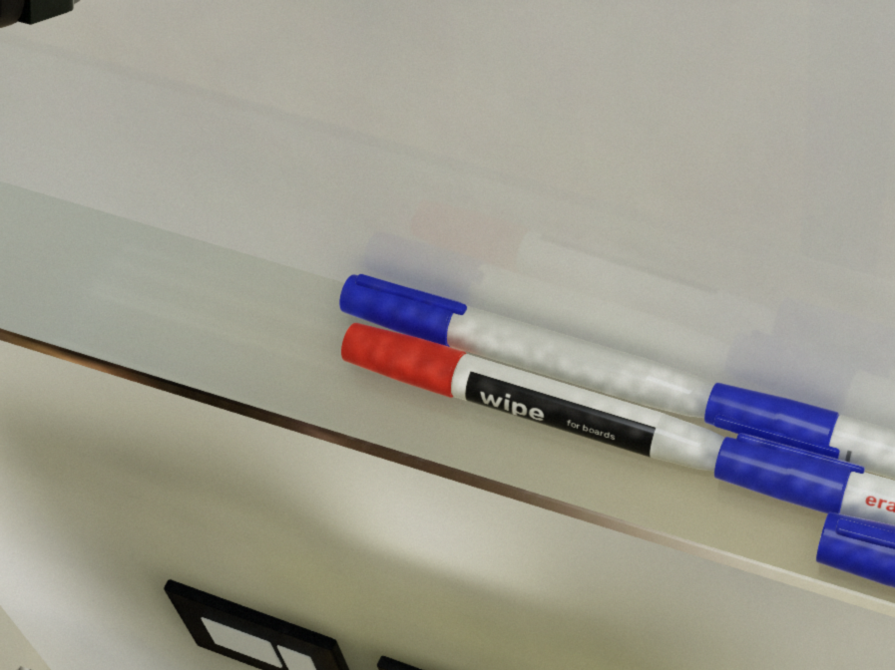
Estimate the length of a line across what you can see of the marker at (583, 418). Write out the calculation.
Real span ≈ 1.6 cm
Opposite edges: (578, 435), (592, 391)
Span in the image = √((592 − 578)² + (435 − 391)²) = 46 px
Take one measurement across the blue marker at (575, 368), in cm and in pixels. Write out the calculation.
Real span ≈ 1.6 cm
Opposite edges: (571, 383), (584, 341)
Span in the image = √((584 − 571)² + (383 − 341)²) = 44 px
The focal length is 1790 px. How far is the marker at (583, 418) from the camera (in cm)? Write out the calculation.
Distance = focal length × real span / span in the image = 1790 × 1.6 / 46 = 62.3 cm
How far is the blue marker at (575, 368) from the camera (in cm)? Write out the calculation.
Distance = focal length × real span / span in the image = 1790 × 1.6 / 44 = 65.1 cm
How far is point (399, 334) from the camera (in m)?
0.632
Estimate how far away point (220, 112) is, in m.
0.608
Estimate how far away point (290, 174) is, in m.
0.623
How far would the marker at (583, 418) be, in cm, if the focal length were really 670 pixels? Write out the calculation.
Distance = focal length × real span / span in the image = 670 × 1.6 / 46 = 23.3 cm
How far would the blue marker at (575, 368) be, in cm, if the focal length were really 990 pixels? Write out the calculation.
Distance = focal length × real span / span in the image = 990 × 1.6 / 44 = 36.0 cm
